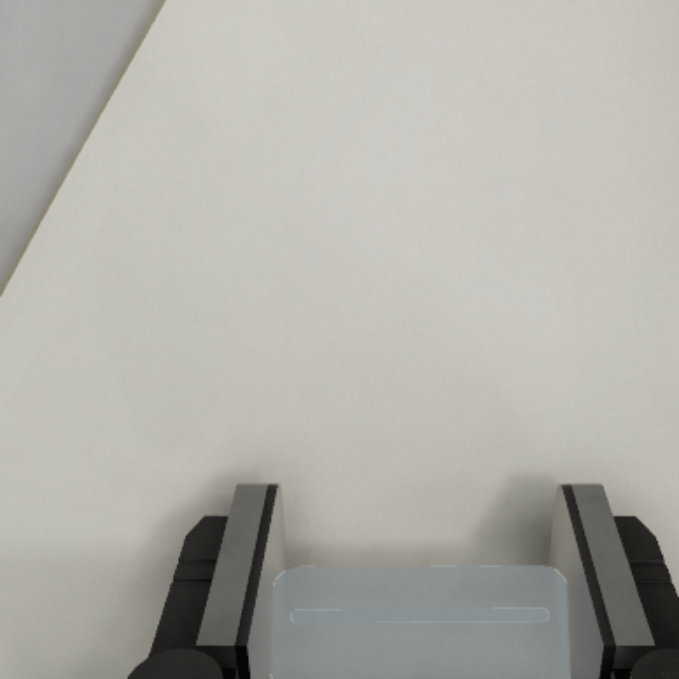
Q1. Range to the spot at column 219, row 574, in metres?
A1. 0.135

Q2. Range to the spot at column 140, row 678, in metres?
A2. 0.118

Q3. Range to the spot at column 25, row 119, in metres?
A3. 0.162

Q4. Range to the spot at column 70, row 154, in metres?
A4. 0.183

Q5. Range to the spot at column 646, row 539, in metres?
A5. 0.144

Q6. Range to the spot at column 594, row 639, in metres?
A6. 0.126

